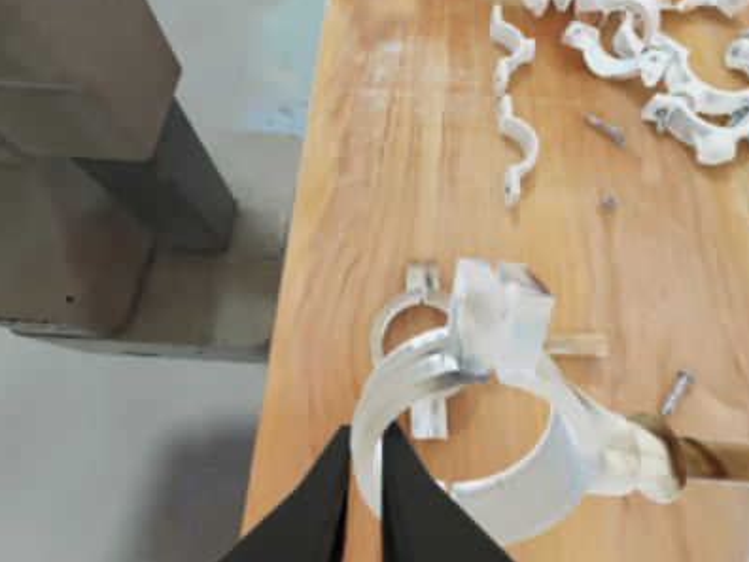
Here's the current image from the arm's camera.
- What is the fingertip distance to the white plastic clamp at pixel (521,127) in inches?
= 10
